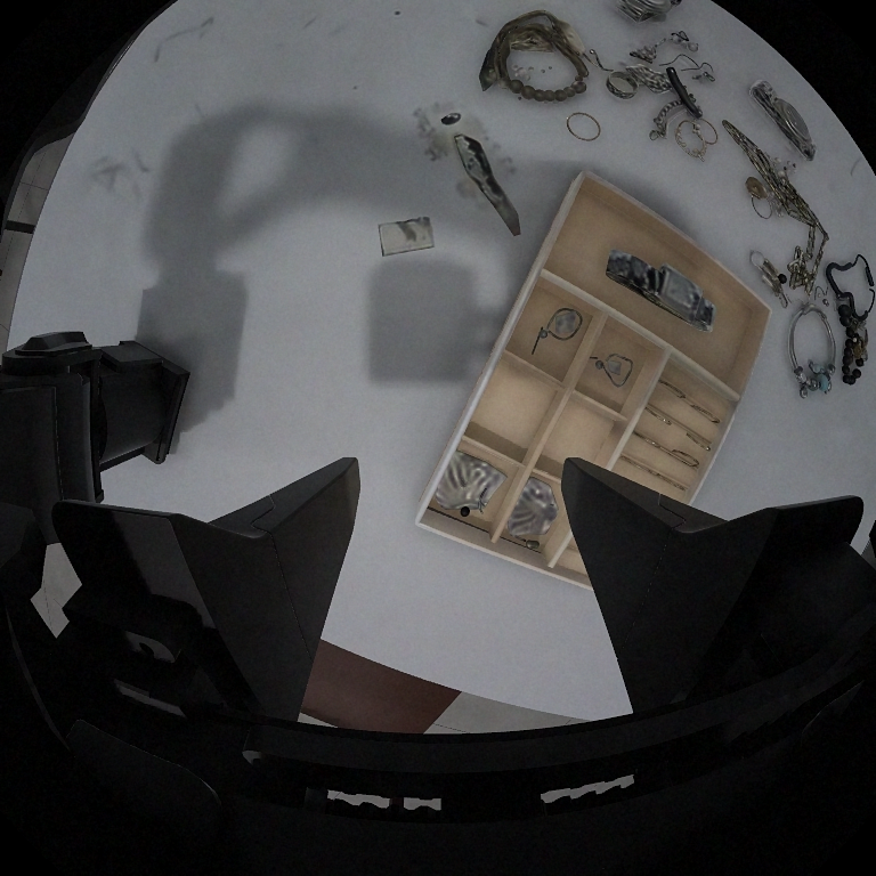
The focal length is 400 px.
(1) sideways move needed to align with the bronze chain necklace? (in cm)
Solution: From here, 27 centimetres right.
(2) Please report the left/right offset of the black beaded bracelet located at (849, 319) from the gripper. (in cm)
Solution: Best guess: 33 centimetres right.
(3) can u tell if the silver wristwatch located at (659, 289) is left or right of gripper
Solution: Right, that's it.
(4) up or down in the cam view to aim at the silver charm bangle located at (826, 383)
Solution: Go up to aim at the silver charm bangle.
(5) Tell the distance of the fingers tips to the brown beaded bracelet located at (570, 47). (in cm)
Solution: I estimate 29 centimetres.
(6) Say the move that gets the fingers lined up with point (108, 399). (in cm)
Solution: Just 18 centimetres left and 1 centimetre up.
(7) to point at point (721, 358) how must the gripper move in left right and up down
(in cm)
Solution: 18 centimetres right and 2 centimetres up to line up with point (721, 358).
